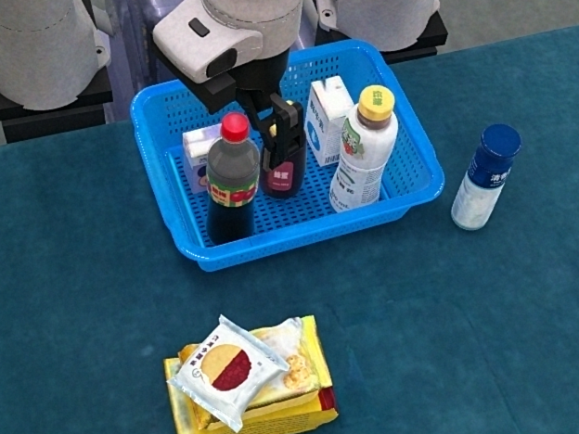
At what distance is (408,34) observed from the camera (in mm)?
1457

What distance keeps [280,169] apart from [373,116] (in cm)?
16.4

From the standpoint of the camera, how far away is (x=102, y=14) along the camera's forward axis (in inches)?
67.50

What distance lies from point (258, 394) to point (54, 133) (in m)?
0.548

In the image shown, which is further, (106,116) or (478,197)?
(106,116)

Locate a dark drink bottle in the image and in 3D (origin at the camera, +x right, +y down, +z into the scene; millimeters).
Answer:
[235, 167], at (-61, -56, 1123)

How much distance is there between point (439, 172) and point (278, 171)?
0.659 ft

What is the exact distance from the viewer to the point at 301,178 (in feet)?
4.251

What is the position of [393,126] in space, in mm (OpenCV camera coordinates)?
(123, -107, 1185)

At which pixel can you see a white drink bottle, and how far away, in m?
(352, 173), 1.244 m

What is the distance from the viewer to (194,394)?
1045 millimetres

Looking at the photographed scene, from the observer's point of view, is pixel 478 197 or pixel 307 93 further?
pixel 307 93

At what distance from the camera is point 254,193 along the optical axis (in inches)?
46.71

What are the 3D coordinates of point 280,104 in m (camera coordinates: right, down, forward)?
(-0.008, -0.104, 0.927)

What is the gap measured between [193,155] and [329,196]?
0.642 ft

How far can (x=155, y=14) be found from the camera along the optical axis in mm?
1463

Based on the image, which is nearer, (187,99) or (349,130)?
(349,130)

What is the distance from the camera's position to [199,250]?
1166mm

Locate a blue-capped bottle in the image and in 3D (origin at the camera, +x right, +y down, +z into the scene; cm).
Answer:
(480, 188), at (23.7, -3.5, 124.8)

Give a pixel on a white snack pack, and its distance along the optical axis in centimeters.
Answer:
(223, 362), 105.0 centimeters

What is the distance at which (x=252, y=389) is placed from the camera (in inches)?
41.00
